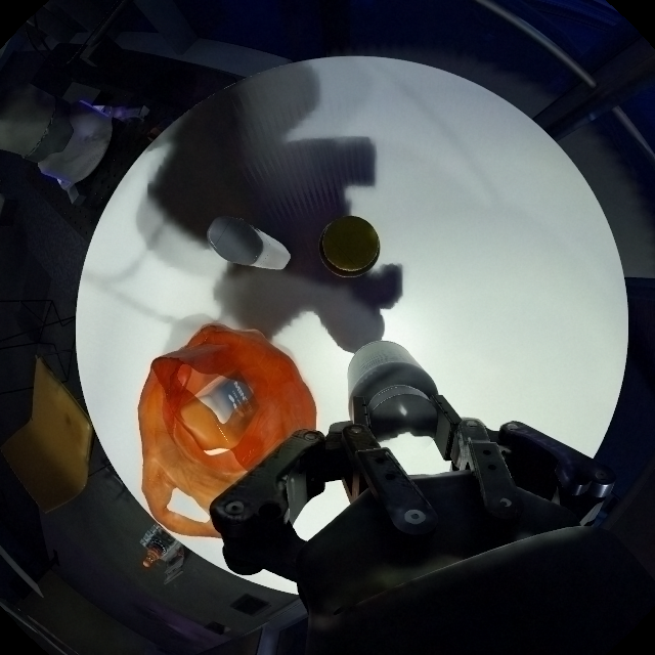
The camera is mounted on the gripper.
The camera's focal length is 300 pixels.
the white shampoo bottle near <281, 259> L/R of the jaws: left
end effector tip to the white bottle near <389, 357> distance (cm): 3
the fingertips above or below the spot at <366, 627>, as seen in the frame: above
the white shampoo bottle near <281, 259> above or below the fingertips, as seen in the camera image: above
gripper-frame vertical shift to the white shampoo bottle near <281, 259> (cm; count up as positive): 9
